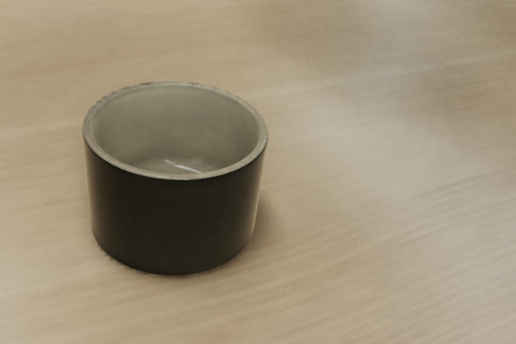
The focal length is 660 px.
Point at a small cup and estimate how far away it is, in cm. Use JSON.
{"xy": [141, 177], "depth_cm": 18.2}
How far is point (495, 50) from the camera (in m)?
0.379
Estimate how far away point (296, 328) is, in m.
0.195
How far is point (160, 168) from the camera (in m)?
0.239
